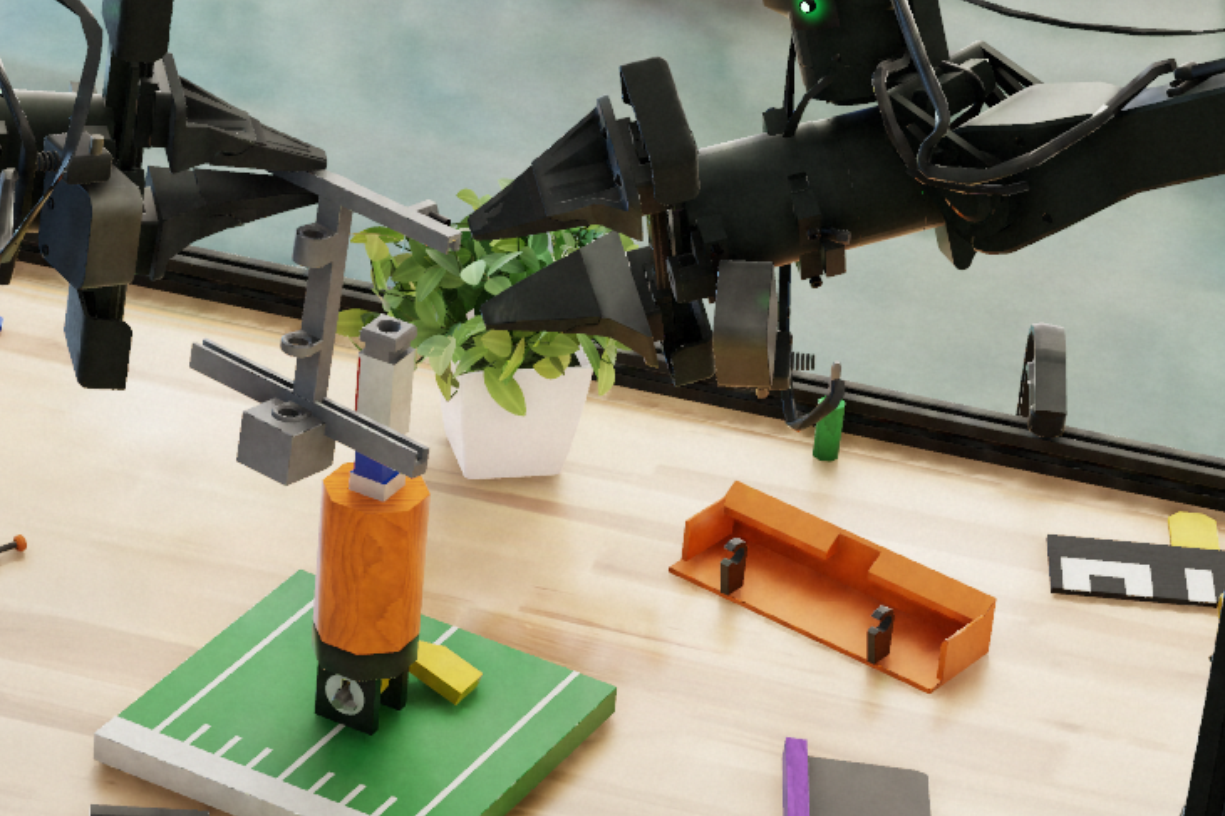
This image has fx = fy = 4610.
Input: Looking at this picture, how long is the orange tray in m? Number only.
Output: 0.16
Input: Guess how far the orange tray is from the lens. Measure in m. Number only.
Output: 2.19
